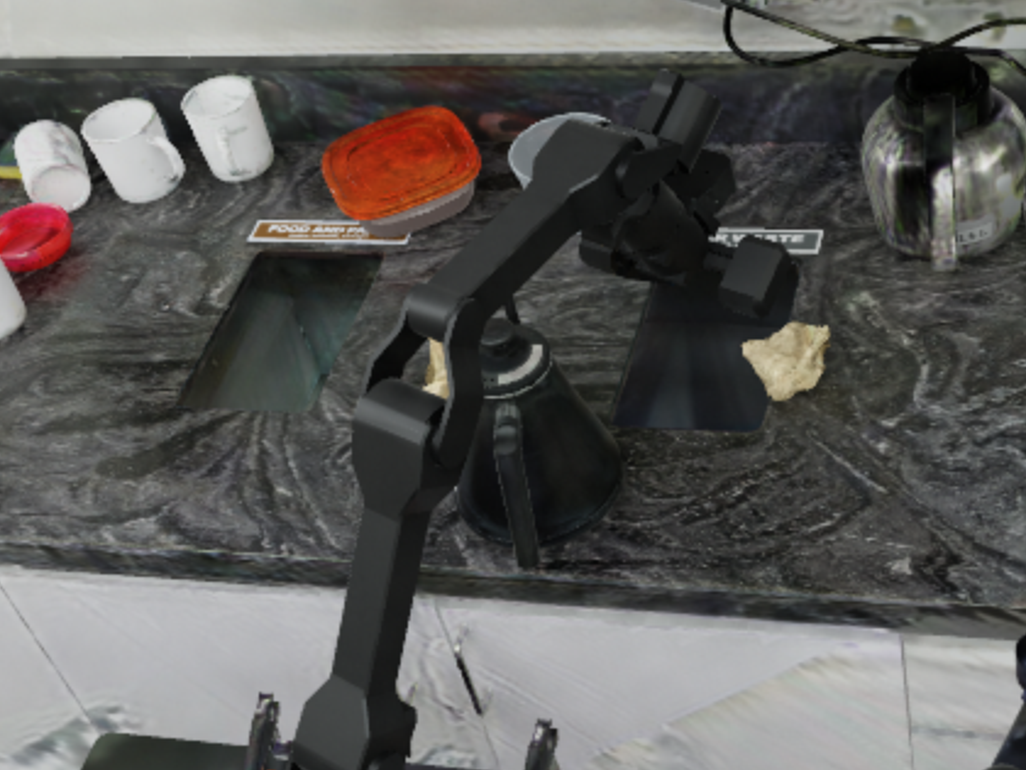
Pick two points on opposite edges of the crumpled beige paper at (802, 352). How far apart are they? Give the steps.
Actual size ≈ 7.2 cm
Endpoints: (757, 375), (827, 340)
Size in pixels = √((827 − 757)² + (375 − 340)²) = 78 px
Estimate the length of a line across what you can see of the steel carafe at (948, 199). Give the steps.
Actual size ≈ 15.7 cm
Endpoints: (941, 95), (954, 268)
Size in pixels = √((954 − 941)² + (268 − 95)²) = 173 px
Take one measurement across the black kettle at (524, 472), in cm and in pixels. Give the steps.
Actual size ≈ 15.0 cm
Endpoints: (462, 520), (597, 418)
Size in pixels = √((597 − 462)² + (520 − 418)²) = 169 px
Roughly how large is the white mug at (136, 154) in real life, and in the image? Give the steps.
Actual size ≈ 11.4 cm
Endpoints: (109, 103), (159, 197)
Size in pixels = √((159 − 109)² + (197 − 103)²) = 106 px
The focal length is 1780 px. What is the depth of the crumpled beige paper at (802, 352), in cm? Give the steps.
Distance = focal length × actual size / size in pixels = 1780 × 7.2 / 78 = 164.3 cm
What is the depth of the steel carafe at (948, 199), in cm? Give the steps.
Distance = focal length × actual size / size in pixels = 1780 × 15.7 / 173 = 161.5 cm
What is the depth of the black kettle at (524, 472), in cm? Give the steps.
Distance = focal length × actual size / size in pixels = 1780 × 15.0 / 169 = 158.0 cm
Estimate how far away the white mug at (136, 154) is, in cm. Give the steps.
Distance = focal length × actual size / size in pixels = 1780 × 11.4 / 106 = 191.4 cm
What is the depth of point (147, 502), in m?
1.654
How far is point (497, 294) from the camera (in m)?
1.280
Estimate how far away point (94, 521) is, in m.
1.648
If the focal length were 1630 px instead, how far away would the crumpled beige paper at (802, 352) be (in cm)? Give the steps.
Distance = focal length × actual size / size in pixels = 1630 × 7.2 / 78 = 150.5 cm
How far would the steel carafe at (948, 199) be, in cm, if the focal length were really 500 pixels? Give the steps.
Distance = focal length × actual size / size in pixels = 500 × 15.7 / 173 = 45.4 cm
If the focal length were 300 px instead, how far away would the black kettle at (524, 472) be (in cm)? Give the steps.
Distance = focal length × actual size / size in pixels = 300 × 15.0 / 169 = 26.6 cm
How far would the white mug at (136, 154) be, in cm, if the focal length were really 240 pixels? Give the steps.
Distance = focal length × actual size / size in pixels = 240 × 11.4 / 106 = 25.8 cm
